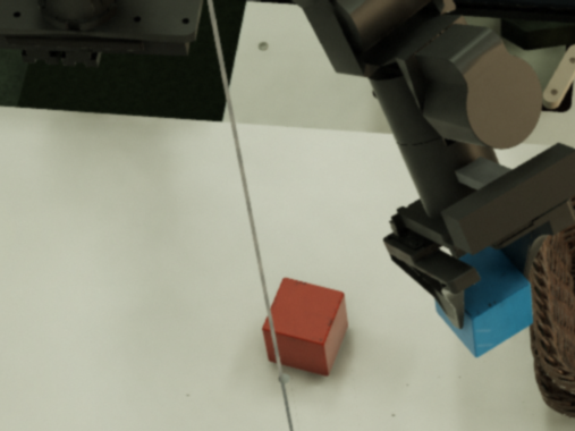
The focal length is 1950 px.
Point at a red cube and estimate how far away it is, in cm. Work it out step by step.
Pixel: (304, 311)
Endpoints: (295, 368), (317, 285)
Size in pixels = sqrt((317 - 295)^2 + (368 - 285)^2) = 86 px
Actual size ≈ 6.9 cm
Distance = focal length * actual size / size in pixels = 1950 * 6.9 / 86 = 156.5 cm
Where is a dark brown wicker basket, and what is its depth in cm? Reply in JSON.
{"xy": [556, 341], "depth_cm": 143.3}
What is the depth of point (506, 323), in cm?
136.6
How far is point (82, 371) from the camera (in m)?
1.536
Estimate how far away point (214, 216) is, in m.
1.609
